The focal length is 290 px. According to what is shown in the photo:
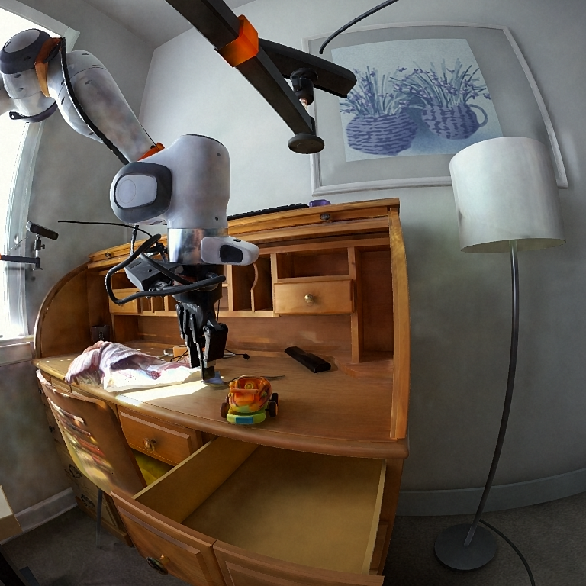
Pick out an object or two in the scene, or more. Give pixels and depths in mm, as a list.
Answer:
- wooden chair (88, 429): 409 mm
- black keyboard (263, 212): 758 mm
- orange toy car (249, 399): 435 mm
- desk drawer (330, 291): 719 mm
- floor lamp (486, 198): 512 mm

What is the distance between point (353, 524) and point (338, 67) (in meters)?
0.667

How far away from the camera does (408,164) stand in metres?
0.849

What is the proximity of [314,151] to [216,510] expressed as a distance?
0.569 metres

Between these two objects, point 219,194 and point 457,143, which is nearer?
point 219,194

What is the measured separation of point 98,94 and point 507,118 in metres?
1.193

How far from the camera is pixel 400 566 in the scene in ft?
2.003

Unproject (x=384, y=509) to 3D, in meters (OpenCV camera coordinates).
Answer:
(0.155, 0.368, 0.377)

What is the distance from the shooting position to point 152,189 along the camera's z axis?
322mm

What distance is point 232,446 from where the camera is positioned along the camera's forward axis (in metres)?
0.532

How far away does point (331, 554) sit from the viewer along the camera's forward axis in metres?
0.293

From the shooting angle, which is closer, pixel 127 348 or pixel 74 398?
pixel 74 398

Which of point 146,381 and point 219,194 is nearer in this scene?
point 219,194

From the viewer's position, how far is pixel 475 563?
0.506 meters

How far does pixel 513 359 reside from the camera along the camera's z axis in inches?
22.89

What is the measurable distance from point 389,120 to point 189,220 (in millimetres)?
870

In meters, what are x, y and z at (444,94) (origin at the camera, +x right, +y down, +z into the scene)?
(0.553, -0.725, 0.776)

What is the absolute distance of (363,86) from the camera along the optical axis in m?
0.877
